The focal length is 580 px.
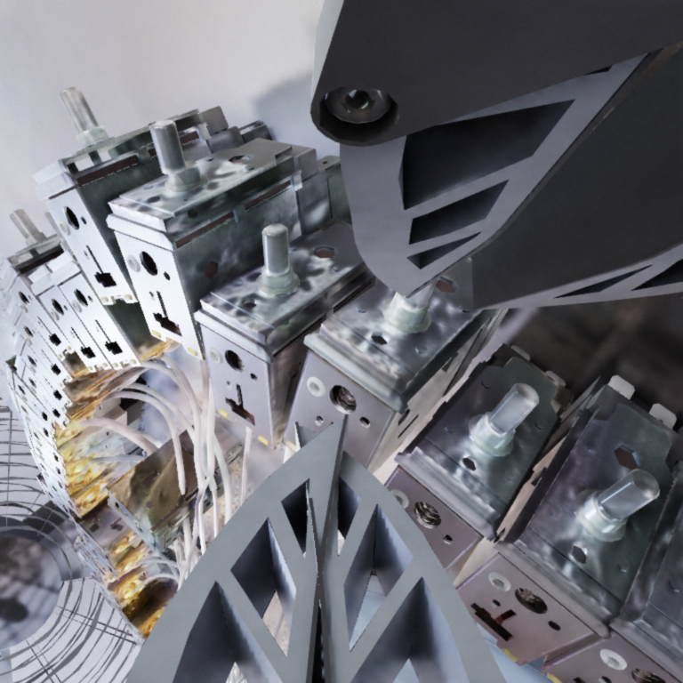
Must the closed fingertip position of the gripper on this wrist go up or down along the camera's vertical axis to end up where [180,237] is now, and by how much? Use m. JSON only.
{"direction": "up", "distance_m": 0.044}

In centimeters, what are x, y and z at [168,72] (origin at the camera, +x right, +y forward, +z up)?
(-6.0, 20.3, 9.3)

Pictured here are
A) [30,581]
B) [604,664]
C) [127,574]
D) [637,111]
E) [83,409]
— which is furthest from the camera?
[30,581]

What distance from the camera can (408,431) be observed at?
0.477ft

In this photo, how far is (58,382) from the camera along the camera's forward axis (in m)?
0.245

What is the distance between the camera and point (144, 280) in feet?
0.481

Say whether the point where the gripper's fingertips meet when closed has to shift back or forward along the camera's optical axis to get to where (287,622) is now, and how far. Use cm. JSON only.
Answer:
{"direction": "back", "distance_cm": 2.0}

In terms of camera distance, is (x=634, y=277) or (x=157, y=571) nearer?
(x=634, y=277)

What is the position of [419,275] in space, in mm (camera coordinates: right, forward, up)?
(12, 94, 11)

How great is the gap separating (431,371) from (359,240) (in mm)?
47

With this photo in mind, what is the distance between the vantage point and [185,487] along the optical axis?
11.95 inches

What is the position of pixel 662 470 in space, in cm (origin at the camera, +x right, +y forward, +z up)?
(6.9, 12.6, -2.8)

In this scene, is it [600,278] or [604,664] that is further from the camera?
[604,664]

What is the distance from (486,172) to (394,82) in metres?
0.024

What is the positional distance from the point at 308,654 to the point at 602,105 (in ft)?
0.225

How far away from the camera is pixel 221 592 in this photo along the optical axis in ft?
0.266

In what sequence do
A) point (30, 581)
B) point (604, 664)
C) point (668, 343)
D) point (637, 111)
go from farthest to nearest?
point (30, 581) > point (668, 343) > point (604, 664) > point (637, 111)

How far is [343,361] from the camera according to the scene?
0.114 meters

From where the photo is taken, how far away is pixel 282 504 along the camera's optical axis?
0.094 metres

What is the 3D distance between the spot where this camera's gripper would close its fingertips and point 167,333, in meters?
0.061

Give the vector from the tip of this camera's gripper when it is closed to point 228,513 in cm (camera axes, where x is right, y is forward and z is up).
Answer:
(-5.1, 16.3, -6.2)

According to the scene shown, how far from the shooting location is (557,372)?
6.59 inches

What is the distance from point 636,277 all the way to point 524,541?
0.174 feet

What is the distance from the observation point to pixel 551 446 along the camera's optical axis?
0.491 ft

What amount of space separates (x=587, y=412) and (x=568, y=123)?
0.100 m

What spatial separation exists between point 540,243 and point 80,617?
3.936ft

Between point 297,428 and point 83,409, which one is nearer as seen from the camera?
point 297,428
